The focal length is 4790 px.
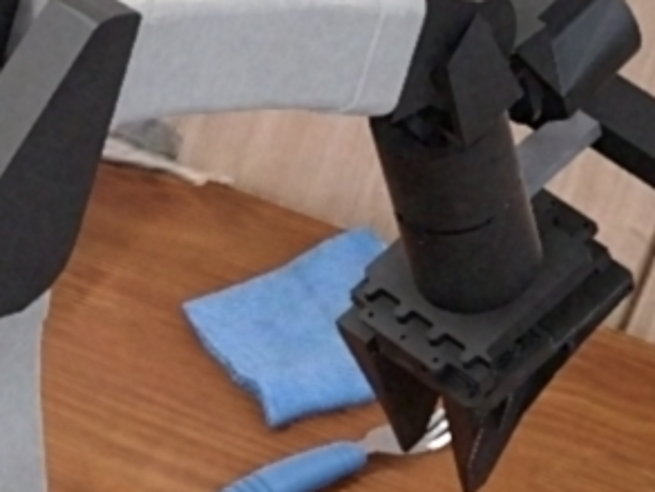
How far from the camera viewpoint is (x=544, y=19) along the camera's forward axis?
1.981 metres

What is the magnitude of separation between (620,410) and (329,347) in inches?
5.69

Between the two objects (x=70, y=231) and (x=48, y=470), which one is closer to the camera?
(x=70, y=231)

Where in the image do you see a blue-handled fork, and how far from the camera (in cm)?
(343,461), 225.4 cm

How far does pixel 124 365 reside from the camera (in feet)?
7.648

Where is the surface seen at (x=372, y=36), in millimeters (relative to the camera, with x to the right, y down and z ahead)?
(18, -82, 1882)

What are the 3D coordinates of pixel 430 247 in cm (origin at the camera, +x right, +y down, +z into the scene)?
(4.3, 0.0, 201.3)

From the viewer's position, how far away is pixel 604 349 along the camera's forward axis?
2346 mm

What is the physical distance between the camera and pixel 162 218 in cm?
243.1

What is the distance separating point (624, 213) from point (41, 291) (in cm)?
60.4

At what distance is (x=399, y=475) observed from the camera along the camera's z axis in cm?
226.5

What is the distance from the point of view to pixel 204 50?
1.818 meters

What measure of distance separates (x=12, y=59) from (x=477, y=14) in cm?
24.7

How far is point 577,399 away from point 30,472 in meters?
0.516

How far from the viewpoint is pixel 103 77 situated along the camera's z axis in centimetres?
174.7

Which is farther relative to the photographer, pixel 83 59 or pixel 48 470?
pixel 48 470

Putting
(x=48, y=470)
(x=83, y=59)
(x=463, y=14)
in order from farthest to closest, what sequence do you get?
(x=48, y=470), (x=463, y=14), (x=83, y=59)

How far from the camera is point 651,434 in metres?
2.292
